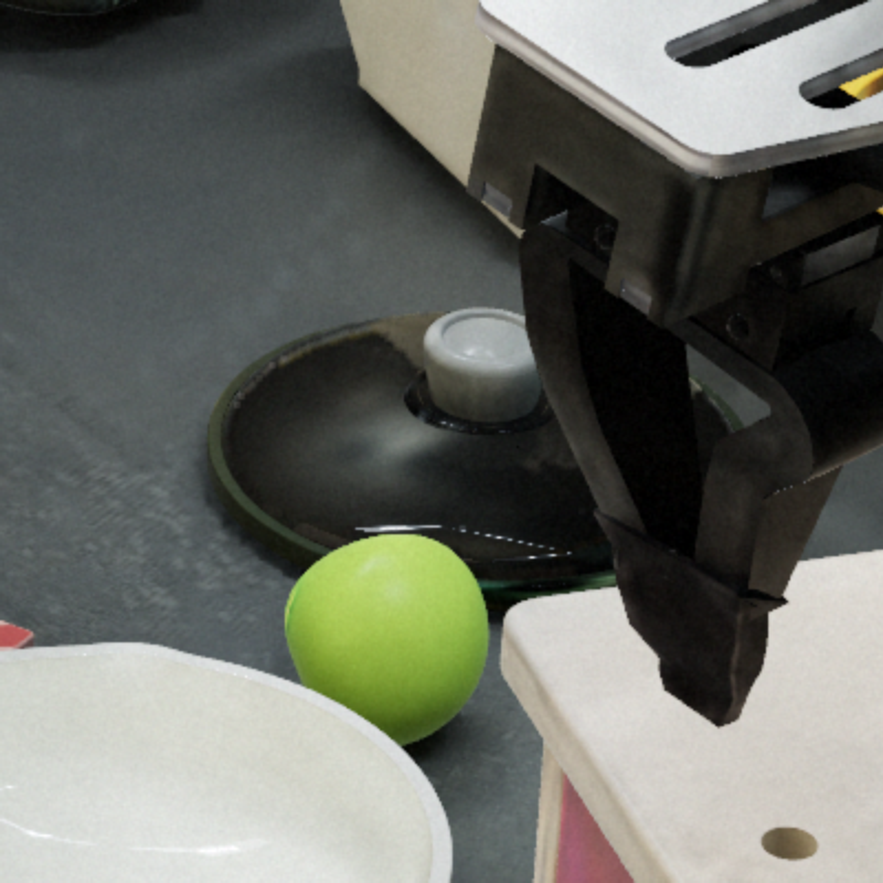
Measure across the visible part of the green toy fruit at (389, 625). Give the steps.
Real size ≈ 3.8 cm
Edge pixels: (304, 573), (478, 680)
Size in pixels = √((478 - 304)² + (680 - 573)²) = 204 px
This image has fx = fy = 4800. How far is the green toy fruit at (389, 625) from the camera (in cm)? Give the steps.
Depth = focal length · real size / size in pixels = 4800 · 3.8 / 204 = 89.4 cm
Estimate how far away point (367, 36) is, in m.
1.137
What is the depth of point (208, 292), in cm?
106.4
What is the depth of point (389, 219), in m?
1.102
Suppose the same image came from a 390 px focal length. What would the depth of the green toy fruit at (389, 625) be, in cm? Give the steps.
Depth = focal length · real size / size in pixels = 390 · 3.8 / 204 = 7.3 cm
